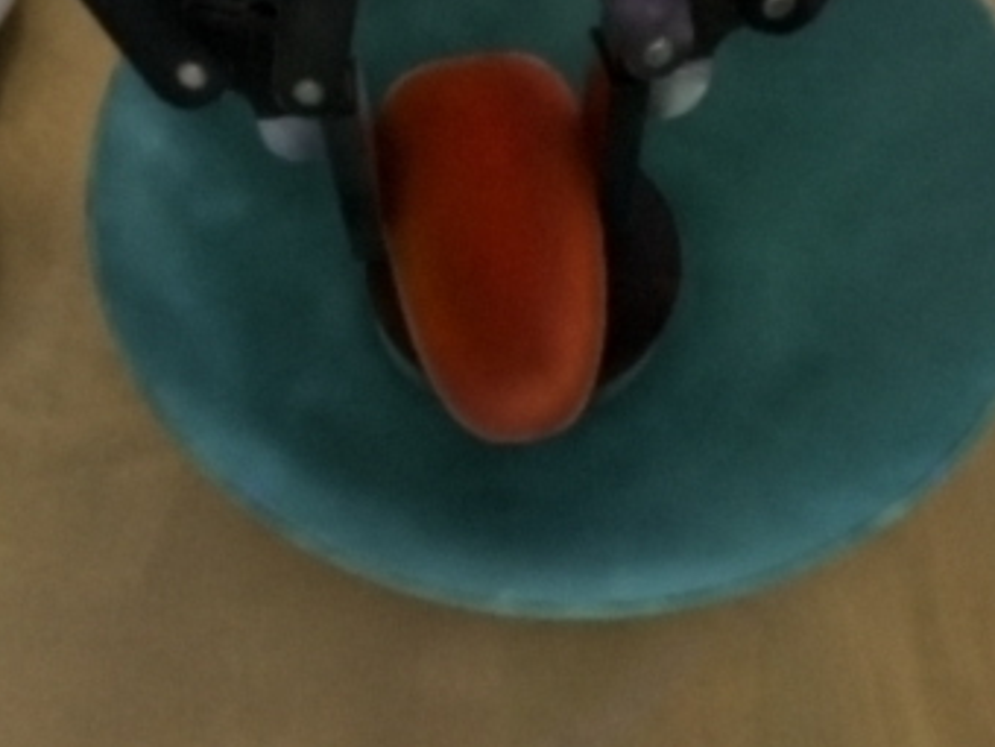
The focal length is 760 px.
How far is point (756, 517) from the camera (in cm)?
14.0
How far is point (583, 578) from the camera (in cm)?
13.4
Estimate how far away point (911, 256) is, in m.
0.15
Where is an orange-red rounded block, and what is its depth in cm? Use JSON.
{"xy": [534, 338], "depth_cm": 14.2}
